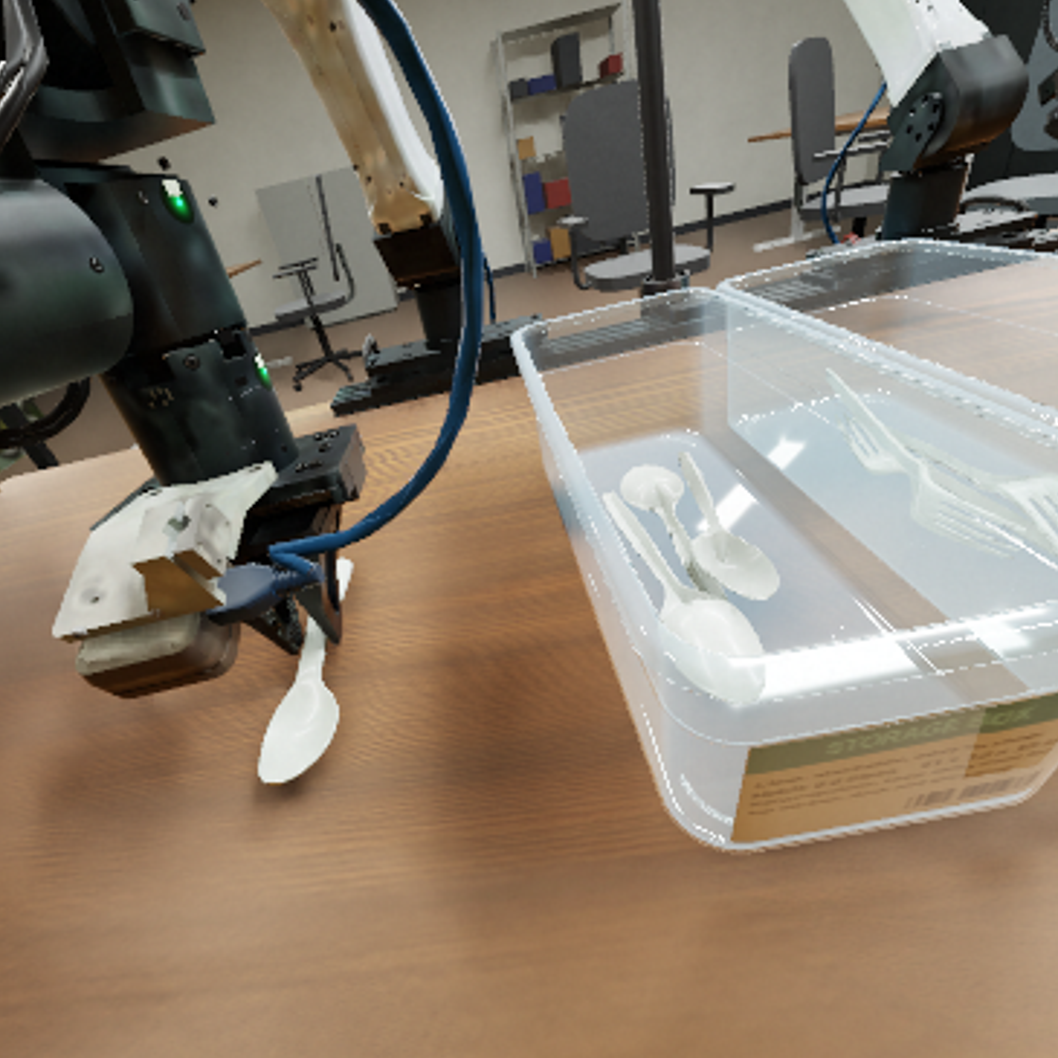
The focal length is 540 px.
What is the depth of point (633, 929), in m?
0.159
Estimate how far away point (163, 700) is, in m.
0.282
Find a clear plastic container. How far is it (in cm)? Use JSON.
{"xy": [992, 604], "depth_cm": 17.6}
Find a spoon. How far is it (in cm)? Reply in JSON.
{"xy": [294, 737], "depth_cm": 23.9}
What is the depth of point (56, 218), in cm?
14.2
